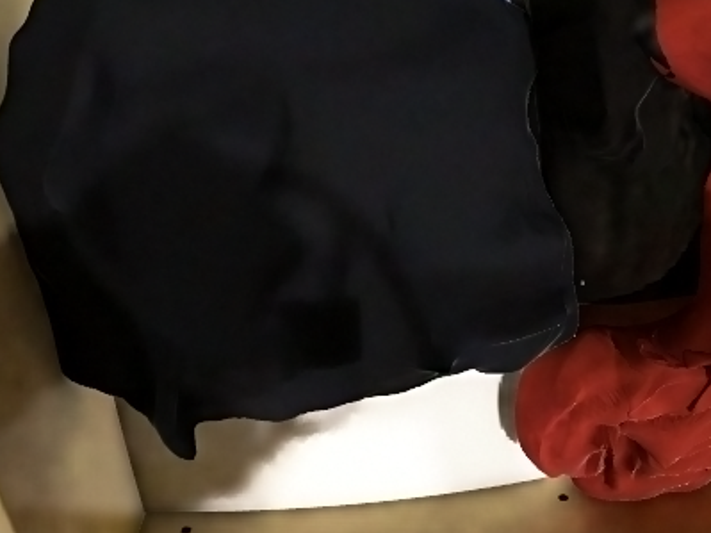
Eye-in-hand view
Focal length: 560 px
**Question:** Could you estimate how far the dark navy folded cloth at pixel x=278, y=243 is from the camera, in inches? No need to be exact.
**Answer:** 8 in

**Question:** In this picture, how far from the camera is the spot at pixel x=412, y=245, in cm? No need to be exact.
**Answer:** 23 cm

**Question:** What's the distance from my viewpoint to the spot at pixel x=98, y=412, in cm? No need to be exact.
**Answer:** 28 cm

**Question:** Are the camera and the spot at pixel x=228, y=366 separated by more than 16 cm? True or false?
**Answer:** true

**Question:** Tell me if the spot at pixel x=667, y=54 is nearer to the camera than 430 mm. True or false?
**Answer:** true

